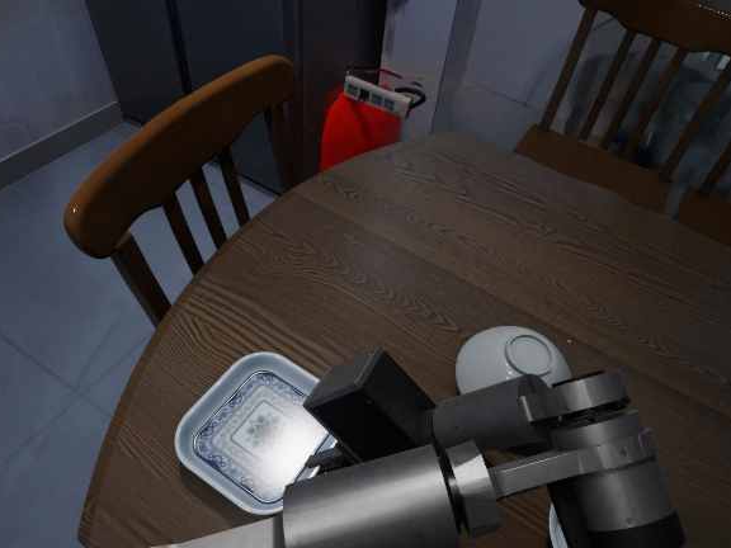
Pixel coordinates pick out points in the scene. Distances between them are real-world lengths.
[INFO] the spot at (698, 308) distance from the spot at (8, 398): 1542 millimetres
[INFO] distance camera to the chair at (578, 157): 1413 millimetres
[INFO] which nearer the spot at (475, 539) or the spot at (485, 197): the spot at (475, 539)
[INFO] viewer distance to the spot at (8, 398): 1341 millimetres
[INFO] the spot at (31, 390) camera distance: 1359 millimetres
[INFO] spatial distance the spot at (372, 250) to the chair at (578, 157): 923 millimetres
